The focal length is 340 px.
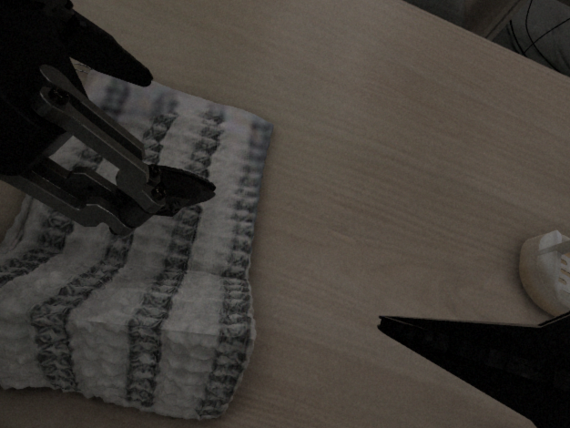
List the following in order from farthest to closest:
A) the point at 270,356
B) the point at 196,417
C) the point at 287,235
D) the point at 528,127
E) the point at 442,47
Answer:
the point at 442,47
the point at 528,127
the point at 287,235
the point at 270,356
the point at 196,417

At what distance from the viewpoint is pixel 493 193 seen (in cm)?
30.3

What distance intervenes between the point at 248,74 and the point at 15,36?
0.192 metres

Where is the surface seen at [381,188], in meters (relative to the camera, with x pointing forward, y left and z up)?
(0.273, -0.078, 0.020)

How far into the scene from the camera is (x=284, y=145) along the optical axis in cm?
26.8

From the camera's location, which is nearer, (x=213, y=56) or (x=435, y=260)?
(x=435, y=260)

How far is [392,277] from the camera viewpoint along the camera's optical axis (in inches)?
9.49

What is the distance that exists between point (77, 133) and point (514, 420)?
0.956 ft

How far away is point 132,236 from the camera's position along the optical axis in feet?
0.665

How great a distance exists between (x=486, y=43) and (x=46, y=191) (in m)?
0.485

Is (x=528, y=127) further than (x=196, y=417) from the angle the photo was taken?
Yes

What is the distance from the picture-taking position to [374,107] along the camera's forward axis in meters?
0.312

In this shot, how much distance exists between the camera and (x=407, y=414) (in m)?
0.203

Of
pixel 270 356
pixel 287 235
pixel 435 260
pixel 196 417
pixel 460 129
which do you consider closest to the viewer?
pixel 196 417

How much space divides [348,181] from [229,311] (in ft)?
0.500

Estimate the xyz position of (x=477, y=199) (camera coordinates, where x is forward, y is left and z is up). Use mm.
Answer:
(295, -169, 12)

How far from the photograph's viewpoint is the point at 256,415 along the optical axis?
0.184 metres

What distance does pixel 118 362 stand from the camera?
0.145m

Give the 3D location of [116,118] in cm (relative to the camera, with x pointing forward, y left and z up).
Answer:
(23.5, 11.8, 6.6)

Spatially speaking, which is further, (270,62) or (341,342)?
(270,62)

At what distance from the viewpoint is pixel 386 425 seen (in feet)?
0.649

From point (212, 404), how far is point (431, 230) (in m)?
0.200

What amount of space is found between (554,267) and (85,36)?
337 mm
